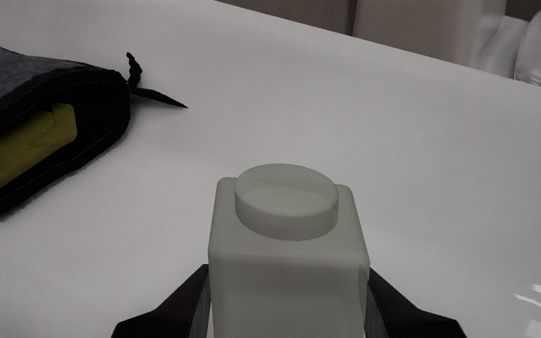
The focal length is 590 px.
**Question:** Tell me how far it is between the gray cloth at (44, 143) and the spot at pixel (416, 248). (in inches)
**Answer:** Estimated: 5.1 in.

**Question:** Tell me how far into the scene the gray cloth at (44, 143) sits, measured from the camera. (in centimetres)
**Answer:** I'd say 20.4 cm.

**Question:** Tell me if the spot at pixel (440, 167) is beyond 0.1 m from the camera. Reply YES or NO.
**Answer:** YES

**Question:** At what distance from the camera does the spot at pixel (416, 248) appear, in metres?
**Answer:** I'd estimate 0.181 m.

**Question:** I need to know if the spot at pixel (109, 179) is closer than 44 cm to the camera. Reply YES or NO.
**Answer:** YES

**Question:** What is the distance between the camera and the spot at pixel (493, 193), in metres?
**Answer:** About 0.178 m from the camera.

